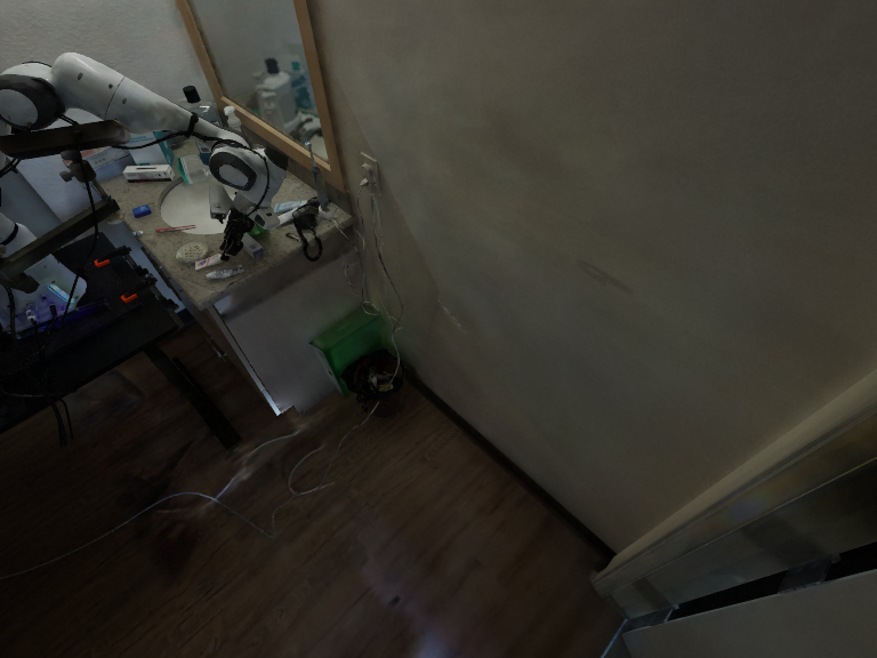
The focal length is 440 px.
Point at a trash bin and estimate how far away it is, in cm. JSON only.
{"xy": [367, 376], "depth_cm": 188.5}
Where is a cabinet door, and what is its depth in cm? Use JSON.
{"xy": [215, 319], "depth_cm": 135.7}
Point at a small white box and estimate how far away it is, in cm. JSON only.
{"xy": [161, 171], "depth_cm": 158.8}
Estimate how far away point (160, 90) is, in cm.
166.4
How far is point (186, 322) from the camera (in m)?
2.30
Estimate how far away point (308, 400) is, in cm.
195.6
